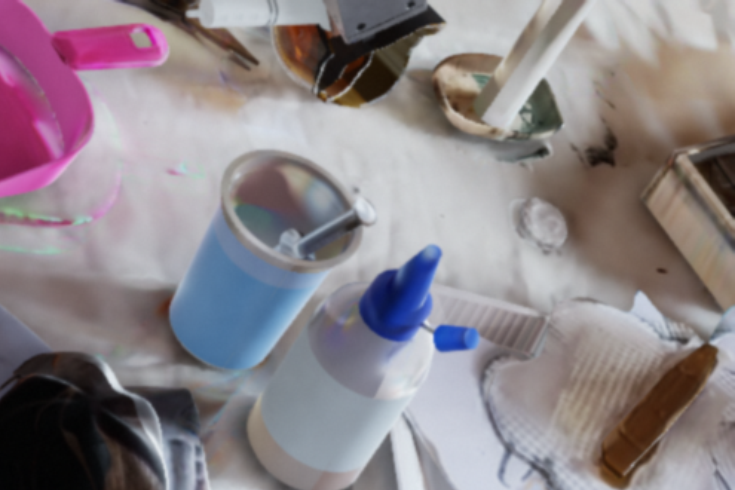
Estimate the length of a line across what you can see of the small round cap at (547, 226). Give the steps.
True size ≈ 3.1 cm
Edges: (522, 202), (562, 241)
Size in the image = √((562 - 522)² + (241 - 202)²) = 56 px
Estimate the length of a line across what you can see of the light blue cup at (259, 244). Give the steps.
True size ≈ 11.2 cm
Edges: (179, 339), (325, 169)
Size in the image = √((325 - 179)² + (339 - 169)²) = 224 px
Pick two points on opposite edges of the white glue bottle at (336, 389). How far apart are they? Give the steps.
True size ≈ 6.1 cm
Edges: (286, 354), (391, 427)
Size in the image = √((391 - 286)² + (427 - 354)²) = 128 px
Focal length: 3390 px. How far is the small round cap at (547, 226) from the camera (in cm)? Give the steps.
Depth = focal length × true size / size in the image = 3390 × 3.1 / 56 = 187.7 cm
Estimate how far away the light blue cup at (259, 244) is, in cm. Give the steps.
Depth = focal length × true size / size in the image = 3390 × 11.2 / 224 = 169.5 cm
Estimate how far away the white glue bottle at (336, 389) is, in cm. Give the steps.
Depth = focal length × true size / size in the image = 3390 × 6.1 / 128 = 161.6 cm
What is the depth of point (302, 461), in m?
1.638
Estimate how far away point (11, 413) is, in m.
1.528
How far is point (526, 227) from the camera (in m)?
1.843
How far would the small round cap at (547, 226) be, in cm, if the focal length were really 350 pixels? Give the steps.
Depth = focal length × true size / size in the image = 350 × 3.1 / 56 = 19.4 cm
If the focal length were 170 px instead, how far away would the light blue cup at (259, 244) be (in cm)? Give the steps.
Depth = focal length × true size / size in the image = 170 × 11.2 / 224 = 8.5 cm
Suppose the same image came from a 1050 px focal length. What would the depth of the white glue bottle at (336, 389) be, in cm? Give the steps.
Depth = focal length × true size / size in the image = 1050 × 6.1 / 128 = 50.0 cm
